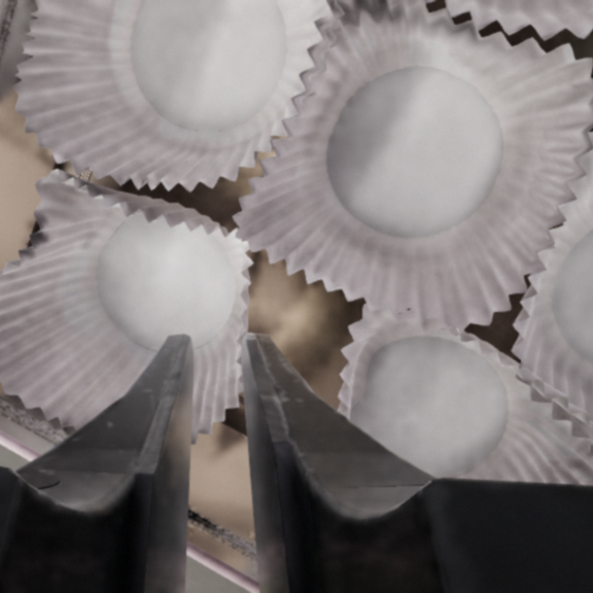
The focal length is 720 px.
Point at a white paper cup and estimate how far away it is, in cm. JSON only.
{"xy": [493, 107], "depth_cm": 16.3}
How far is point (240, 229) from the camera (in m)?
0.152
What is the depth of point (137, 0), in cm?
17.8
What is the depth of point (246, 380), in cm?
14.1
